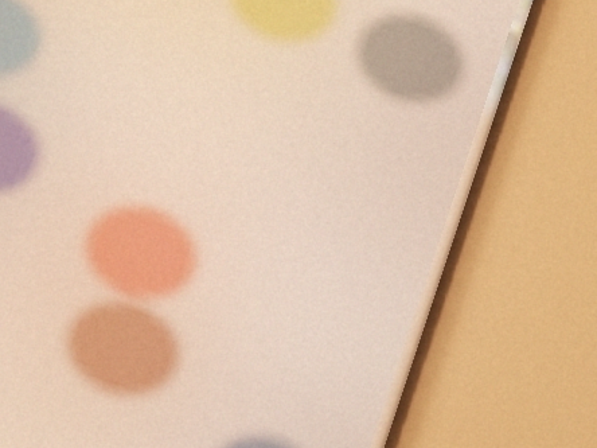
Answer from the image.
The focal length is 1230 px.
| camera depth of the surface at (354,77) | 17.4 cm |
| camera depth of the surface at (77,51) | 17.4 cm |
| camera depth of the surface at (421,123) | 17.4 cm |
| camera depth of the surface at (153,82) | 17.3 cm |
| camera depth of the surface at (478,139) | 17.4 cm |
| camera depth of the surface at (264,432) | 16.8 cm |
